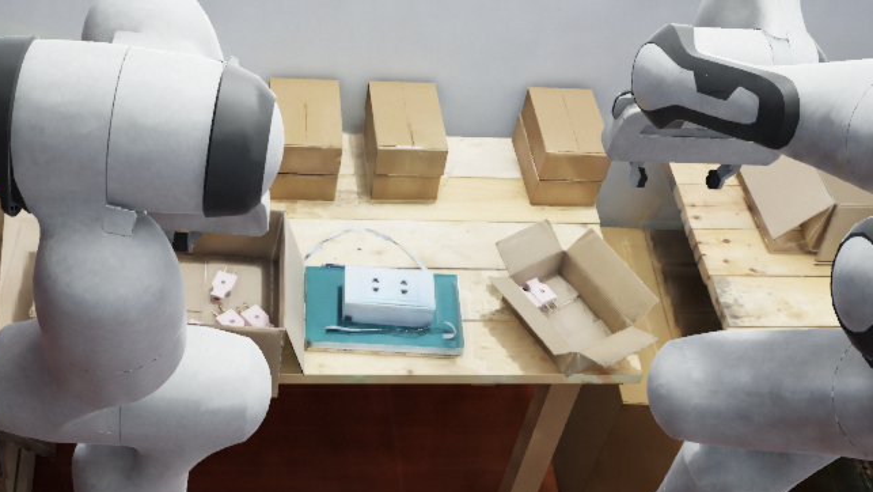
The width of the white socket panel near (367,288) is 0.08 meters.
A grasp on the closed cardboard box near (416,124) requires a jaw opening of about 0.11 meters.
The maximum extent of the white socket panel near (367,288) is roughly 0.12 meters.
